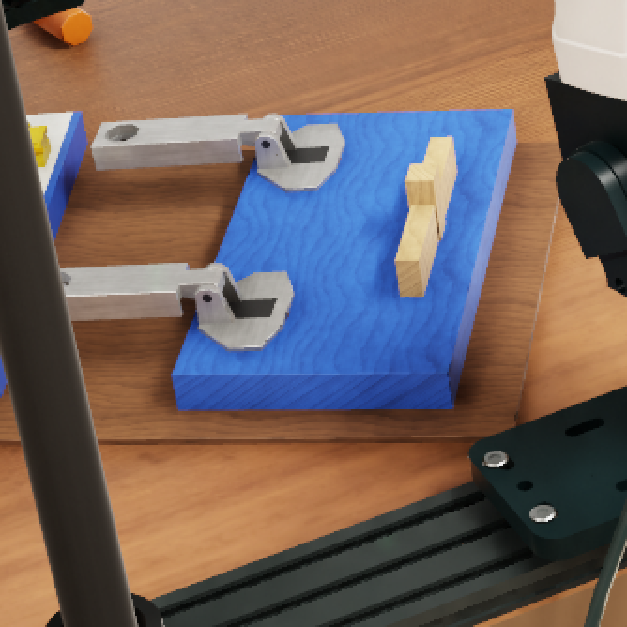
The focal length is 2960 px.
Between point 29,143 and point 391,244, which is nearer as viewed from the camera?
point 29,143

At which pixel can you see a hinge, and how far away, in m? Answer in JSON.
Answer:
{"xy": [220, 308], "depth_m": 1.209}

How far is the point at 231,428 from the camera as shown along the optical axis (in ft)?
3.887

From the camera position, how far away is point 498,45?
1434 mm

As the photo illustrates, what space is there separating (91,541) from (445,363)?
0.231 meters

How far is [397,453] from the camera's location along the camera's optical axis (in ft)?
3.813

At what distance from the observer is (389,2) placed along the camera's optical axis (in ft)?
4.883

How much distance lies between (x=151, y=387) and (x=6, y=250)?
300 mm

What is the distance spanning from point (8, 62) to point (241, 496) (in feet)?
0.992

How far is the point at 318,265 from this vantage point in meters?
1.245

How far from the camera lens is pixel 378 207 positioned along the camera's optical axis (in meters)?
1.279

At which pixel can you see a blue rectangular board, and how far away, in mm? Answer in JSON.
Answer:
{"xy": [395, 218], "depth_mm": 1269}

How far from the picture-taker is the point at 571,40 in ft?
3.404

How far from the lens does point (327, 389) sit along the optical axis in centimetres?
118.0

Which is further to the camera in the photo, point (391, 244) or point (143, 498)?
point (391, 244)

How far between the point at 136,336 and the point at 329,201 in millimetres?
107

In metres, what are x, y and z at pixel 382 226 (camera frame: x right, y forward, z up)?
(0.029, 1.265, 0.037)

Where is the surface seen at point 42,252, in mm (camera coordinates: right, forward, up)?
(-85, 929, 19)
